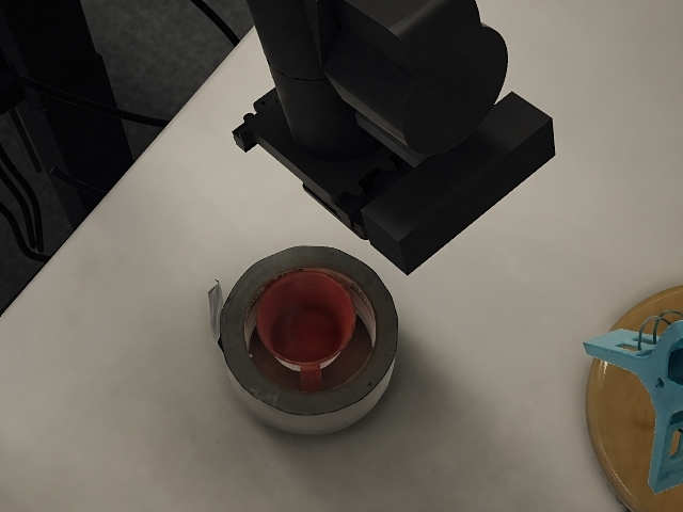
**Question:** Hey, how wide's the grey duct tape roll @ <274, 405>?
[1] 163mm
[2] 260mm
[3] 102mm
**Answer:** [3] 102mm

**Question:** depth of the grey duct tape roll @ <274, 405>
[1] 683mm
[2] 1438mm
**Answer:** [1] 683mm

